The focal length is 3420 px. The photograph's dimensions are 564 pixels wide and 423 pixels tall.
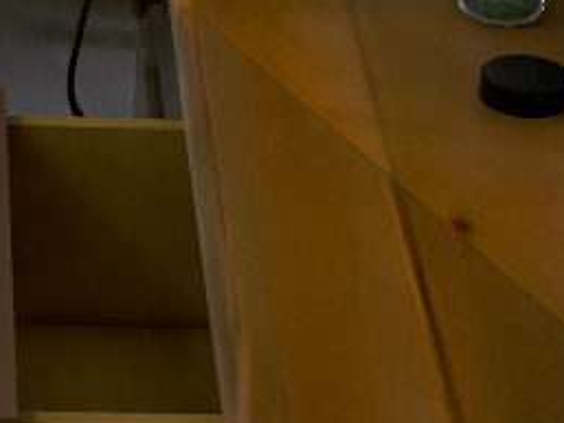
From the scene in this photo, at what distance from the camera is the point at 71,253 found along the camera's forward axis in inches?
73.35

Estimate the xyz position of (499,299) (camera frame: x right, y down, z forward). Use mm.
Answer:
(92, 37, 1454)

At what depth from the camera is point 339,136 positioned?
1581 mm

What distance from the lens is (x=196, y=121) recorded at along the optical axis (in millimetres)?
1594

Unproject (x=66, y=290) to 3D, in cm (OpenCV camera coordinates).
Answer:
(-11.8, 4.3, 187.4)

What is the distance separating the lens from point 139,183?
184.7 cm

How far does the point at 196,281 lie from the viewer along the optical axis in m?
1.88

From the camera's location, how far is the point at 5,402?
1.55 meters

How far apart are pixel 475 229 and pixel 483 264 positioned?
0.03m

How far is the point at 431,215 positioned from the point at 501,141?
87 millimetres

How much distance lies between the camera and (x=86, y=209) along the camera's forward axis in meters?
1.85

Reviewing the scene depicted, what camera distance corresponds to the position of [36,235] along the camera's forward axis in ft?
6.09

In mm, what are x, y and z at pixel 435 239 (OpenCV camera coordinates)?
(67, 12, 1498)

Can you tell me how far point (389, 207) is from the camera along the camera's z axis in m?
1.52

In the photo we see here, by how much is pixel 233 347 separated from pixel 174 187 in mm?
451
